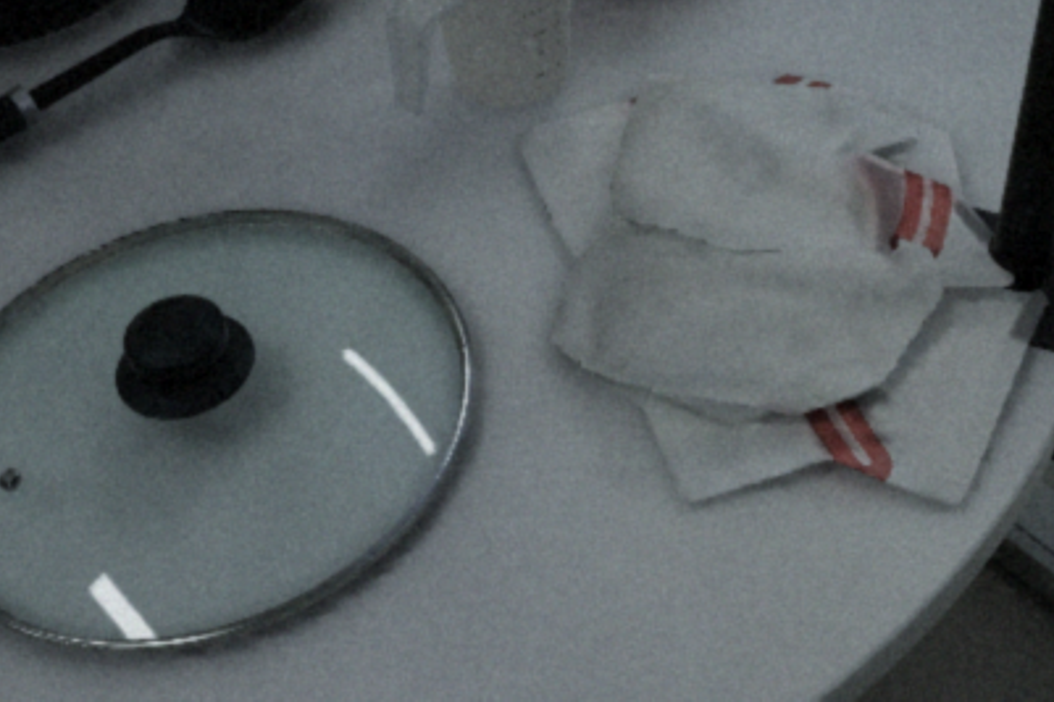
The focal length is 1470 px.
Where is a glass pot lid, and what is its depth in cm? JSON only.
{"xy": [237, 445], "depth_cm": 61.9}
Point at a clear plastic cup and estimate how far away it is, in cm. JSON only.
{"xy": [524, 19], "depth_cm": 77.7}
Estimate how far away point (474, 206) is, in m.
0.77
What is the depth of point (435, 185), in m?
0.78
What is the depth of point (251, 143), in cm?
81.2
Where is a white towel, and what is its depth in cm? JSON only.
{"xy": [713, 206], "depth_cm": 71.1}
